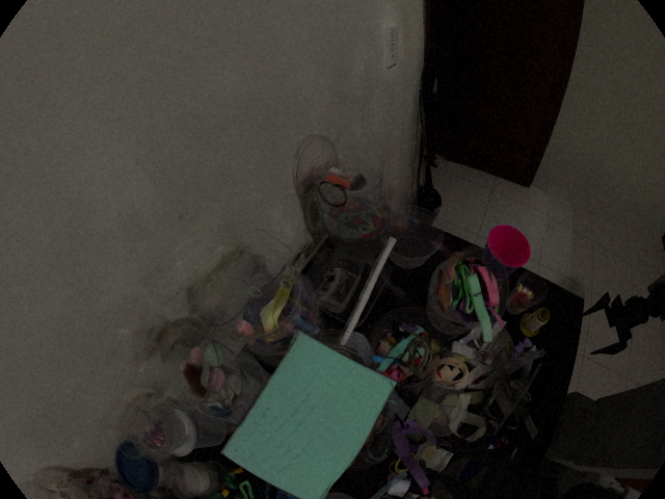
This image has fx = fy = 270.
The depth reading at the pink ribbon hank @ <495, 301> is 423 millimetres.
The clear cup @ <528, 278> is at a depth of 480 millimetres.
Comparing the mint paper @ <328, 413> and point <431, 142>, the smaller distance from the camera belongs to the mint paper @ <328, 413>.
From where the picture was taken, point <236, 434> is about 291 millimetres away.
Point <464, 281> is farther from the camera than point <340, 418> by 124 millimetres.
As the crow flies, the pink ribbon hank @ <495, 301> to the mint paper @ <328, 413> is 340 millimetres.
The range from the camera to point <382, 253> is 528 millimetres.
